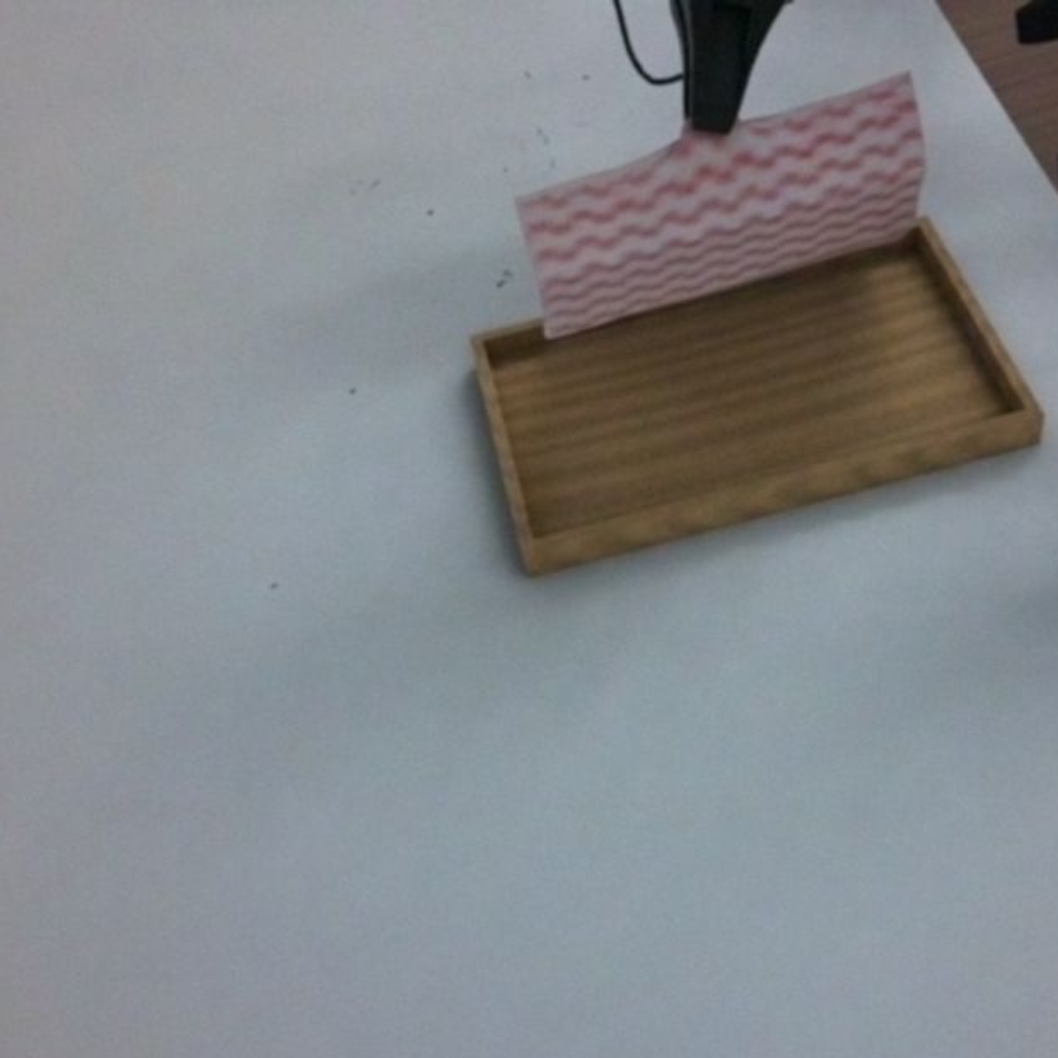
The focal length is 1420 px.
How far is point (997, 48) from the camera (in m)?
2.352
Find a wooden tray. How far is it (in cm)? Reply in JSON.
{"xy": [941, 458], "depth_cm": 85.0}
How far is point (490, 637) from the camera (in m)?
0.838
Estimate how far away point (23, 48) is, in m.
1.332
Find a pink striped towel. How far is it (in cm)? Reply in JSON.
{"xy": [720, 188], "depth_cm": 79.4}
